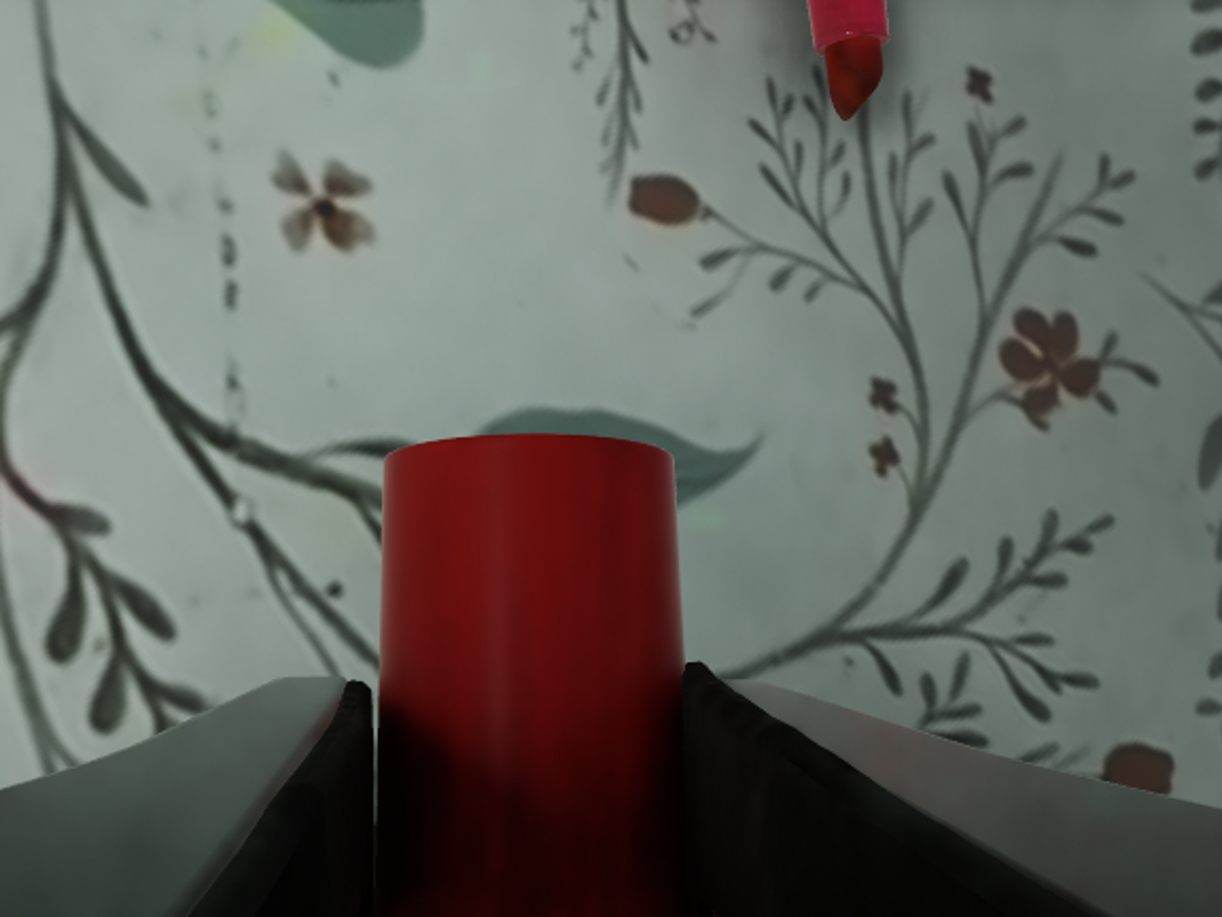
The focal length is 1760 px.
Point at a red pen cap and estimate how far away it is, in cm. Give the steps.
Location: (493, 824)
Endpoints: (379, 675), (680, 675)
Apparent span = 680 - 379 = 301 px
True span ≈ 1.5 cm
Depth = focal length * true span / apparent span = 1760 * 1.5 / 301 = 8.8 cm
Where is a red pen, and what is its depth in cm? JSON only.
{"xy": [841, 43], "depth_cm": 18.7}
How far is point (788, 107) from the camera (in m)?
0.20
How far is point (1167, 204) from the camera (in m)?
0.21
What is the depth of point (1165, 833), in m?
0.05
